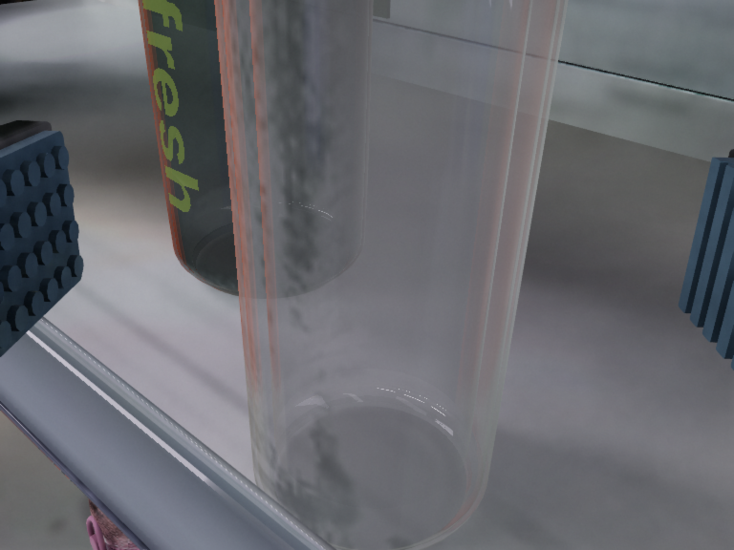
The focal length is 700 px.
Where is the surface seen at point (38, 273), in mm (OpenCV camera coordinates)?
(-42, 0, 90)

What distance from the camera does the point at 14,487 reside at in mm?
713

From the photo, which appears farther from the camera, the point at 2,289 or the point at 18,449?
the point at 18,449

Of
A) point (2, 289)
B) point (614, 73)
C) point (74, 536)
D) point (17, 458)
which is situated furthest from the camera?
point (17, 458)

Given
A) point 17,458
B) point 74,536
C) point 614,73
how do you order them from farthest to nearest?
point 17,458 > point 74,536 > point 614,73

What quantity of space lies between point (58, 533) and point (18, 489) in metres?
0.079

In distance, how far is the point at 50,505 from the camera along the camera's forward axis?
69.5 centimetres

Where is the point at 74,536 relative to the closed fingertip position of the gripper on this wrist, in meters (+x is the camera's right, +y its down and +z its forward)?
(-0.283, 0.263, 0.556)

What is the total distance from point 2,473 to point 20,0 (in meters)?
0.546

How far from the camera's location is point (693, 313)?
9.6 centimetres

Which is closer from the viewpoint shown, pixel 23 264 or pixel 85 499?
pixel 23 264

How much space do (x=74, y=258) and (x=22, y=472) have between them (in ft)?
2.422

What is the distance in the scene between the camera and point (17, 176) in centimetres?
8.1

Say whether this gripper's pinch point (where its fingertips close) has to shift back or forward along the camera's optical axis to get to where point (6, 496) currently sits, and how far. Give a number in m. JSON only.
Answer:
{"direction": "forward", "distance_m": 0.592}

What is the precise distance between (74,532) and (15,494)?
0.086 m

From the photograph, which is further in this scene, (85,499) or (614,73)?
(85,499)

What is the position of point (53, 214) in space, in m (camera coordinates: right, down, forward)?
(-0.041, -0.008, 0.091)

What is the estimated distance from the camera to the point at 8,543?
656 millimetres

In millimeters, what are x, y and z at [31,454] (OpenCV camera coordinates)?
(-362, 193, 752)

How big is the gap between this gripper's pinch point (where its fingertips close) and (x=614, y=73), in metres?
0.316

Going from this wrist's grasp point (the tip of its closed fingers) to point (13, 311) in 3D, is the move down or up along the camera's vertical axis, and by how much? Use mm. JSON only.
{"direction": "down", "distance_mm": 18}

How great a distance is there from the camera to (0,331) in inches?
3.12

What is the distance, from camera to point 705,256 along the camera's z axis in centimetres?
9.3

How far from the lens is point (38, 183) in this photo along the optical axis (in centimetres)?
8.9

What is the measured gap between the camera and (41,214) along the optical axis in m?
0.088
